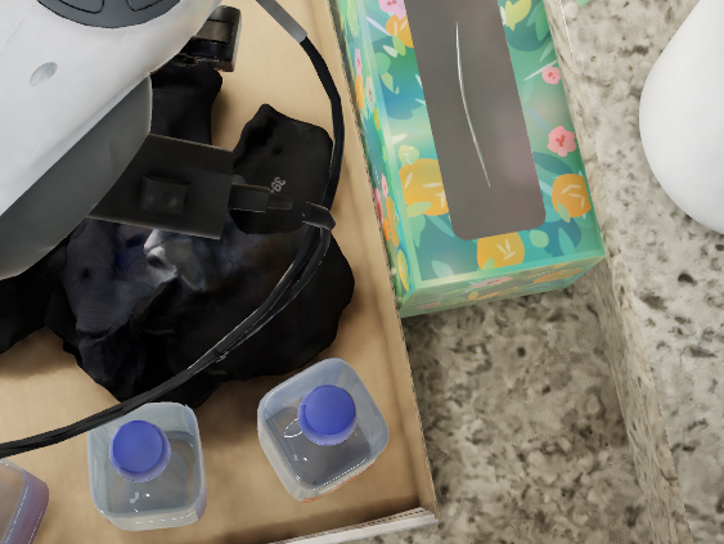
**What's the 3D distance the spot at [484, 538] to the spot at [220, 504]? Tell me briefly.**
Just about 16.8 cm.

**Depth to the spot at [336, 542], please. Tell me briefly.**
Maybe 88.3 cm.

**what is distance of the spot at [484, 538] to the camera
Tell me briefly.**
93.0 cm.

**How far from the camera would you say the spot at [220, 504] is? Tell me briefly.**
Close to 91.7 cm.

**Please report the distance between the lens and the spot at [12, 373]. Tell me briefly.**
It's about 92.4 cm away.

**The spot at [241, 57] or the spot at [643, 344]: which one is farther away from the camera? Tell me briefly.**
That would be the spot at [241, 57].

**For this image, determine the depth of the spot at [185, 363]. Tell me briefly.**
Looks like 89.6 cm.

